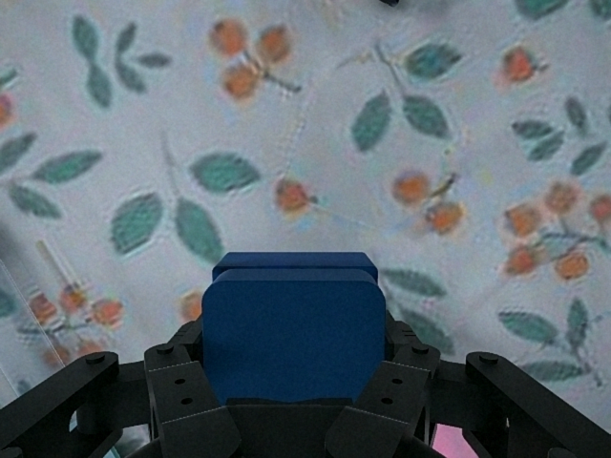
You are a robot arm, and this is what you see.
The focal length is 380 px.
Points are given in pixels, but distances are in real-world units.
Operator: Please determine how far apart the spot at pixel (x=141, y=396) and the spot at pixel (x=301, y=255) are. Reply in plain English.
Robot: The spot at pixel (x=301, y=255) lies at a distance from the spot at pixel (x=141, y=396) of about 8.1 cm.
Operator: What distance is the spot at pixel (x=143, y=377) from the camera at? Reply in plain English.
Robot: The scene depth at the spot at pixel (x=143, y=377) is 11.1 cm.
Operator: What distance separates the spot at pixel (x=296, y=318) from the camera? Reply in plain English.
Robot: Looking through the camera, the spot at pixel (x=296, y=318) is about 12.9 cm away.
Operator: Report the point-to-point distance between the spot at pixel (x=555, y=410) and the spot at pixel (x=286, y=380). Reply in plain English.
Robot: The spot at pixel (x=555, y=410) and the spot at pixel (x=286, y=380) are 7.8 cm apart.
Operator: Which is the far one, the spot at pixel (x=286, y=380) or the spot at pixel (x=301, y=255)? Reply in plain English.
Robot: Seen from the camera, of the spot at pixel (x=286, y=380) and the spot at pixel (x=301, y=255) the further one is the spot at pixel (x=301, y=255).
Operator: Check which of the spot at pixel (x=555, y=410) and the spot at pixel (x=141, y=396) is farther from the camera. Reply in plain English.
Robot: Depth comparison of the spot at pixel (x=555, y=410) and the spot at pixel (x=141, y=396): the farther is the spot at pixel (x=141, y=396).
